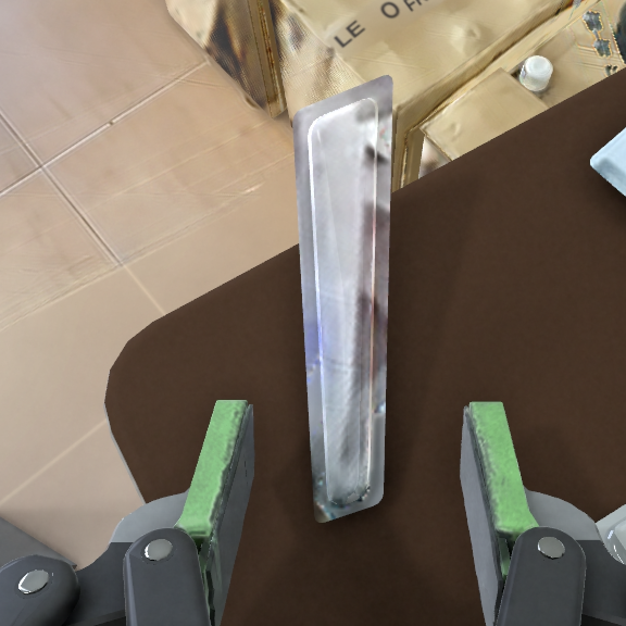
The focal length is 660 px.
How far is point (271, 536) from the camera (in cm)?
17.2
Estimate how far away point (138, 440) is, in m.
0.180
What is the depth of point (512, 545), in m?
0.118
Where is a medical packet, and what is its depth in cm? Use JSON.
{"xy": [339, 201], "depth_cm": 15.6}
